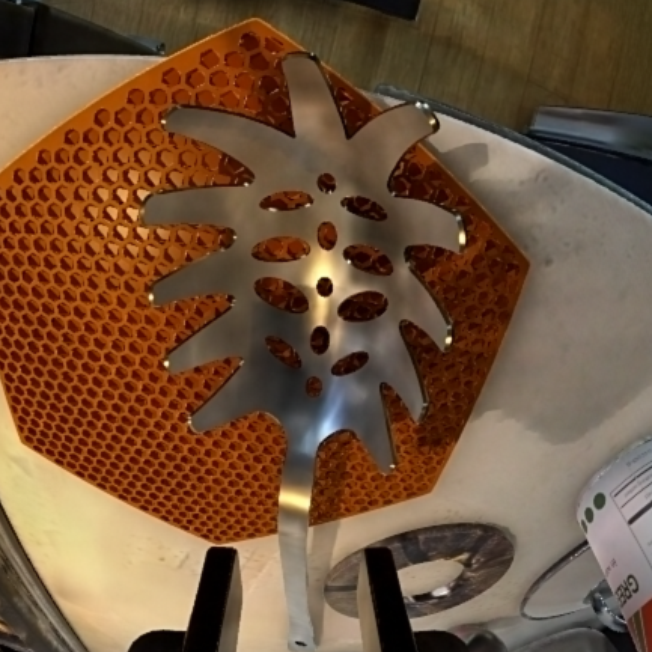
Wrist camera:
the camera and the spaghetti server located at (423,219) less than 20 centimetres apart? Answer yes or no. yes
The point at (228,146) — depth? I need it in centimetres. I'd say 7.6 centimetres.
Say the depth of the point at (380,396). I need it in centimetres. 10.0 centimetres, roughly.
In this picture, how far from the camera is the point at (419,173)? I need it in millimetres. Roughly 100 millimetres.
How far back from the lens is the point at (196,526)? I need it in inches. The point at (196,526) sits about 6.2 inches away.
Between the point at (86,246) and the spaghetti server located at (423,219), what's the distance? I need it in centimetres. Around 8.8 centimetres.
